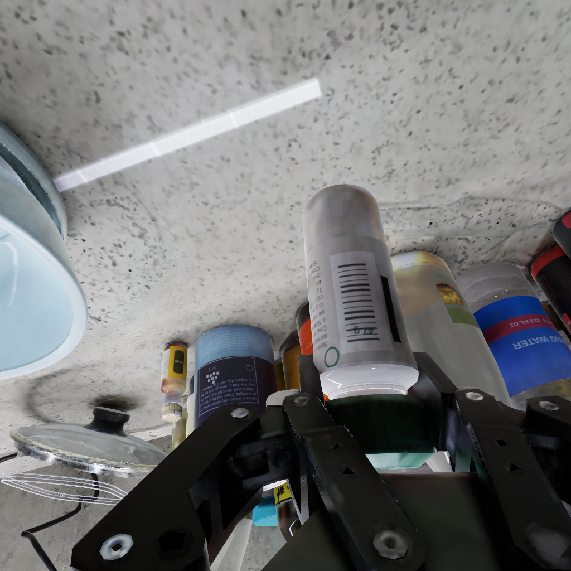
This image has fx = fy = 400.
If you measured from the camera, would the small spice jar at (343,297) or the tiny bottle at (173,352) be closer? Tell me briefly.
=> That would be the small spice jar.
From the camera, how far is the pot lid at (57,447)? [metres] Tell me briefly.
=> It's about 0.405 metres away.
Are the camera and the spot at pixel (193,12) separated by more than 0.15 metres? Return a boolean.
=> True
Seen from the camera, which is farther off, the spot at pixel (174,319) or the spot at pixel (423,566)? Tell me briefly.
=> The spot at pixel (174,319) is the more distant one.
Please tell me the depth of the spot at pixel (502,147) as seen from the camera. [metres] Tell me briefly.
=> I'd estimate 0.277 metres.
